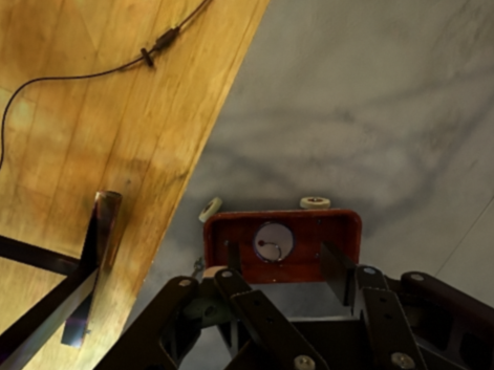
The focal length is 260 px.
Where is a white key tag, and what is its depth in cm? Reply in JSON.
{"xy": [285, 241], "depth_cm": 18.2}
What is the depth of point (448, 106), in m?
0.19
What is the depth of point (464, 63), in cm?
18.2
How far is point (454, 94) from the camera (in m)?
0.19
